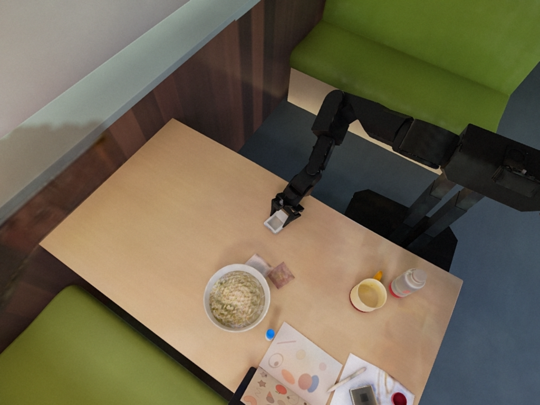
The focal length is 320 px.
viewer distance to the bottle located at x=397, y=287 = 1.0 m
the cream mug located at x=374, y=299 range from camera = 1.1 m
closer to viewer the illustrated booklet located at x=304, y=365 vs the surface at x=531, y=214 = the illustrated booklet located at x=304, y=365
